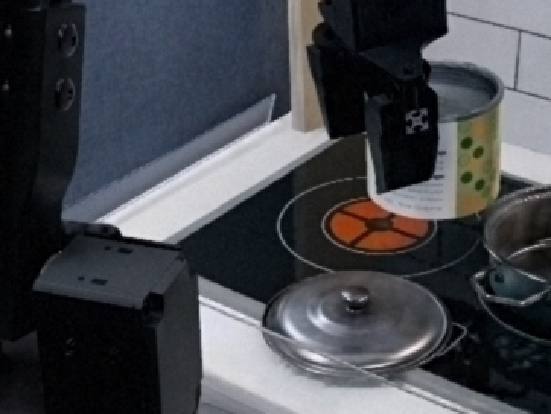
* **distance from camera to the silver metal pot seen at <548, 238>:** 75.1 cm.
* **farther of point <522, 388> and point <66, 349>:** Point <522, 388>.
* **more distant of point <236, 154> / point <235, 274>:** Point <236, 154>.
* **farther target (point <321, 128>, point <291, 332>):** Point <321, 128>.
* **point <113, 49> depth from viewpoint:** 98.9 cm.
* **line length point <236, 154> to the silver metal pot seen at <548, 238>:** 20.2 cm.
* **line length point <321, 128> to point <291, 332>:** 23.7 cm.
